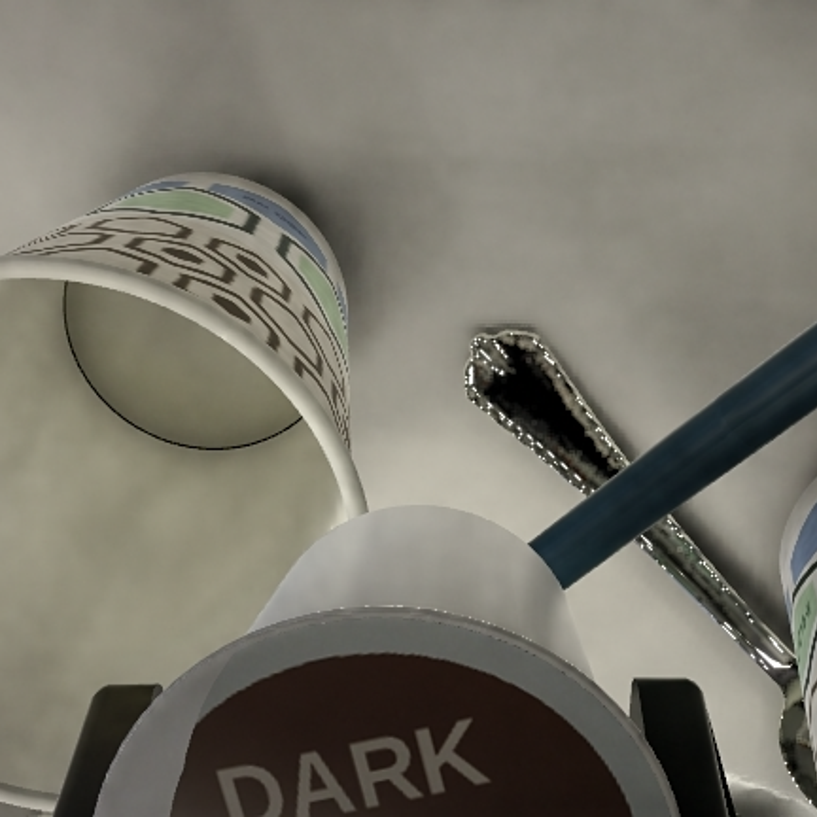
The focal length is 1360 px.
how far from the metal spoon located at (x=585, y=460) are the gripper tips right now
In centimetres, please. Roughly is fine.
Measured from the fingertips, the metal spoon located at (x=585, y=460) is 17 centimeters away.

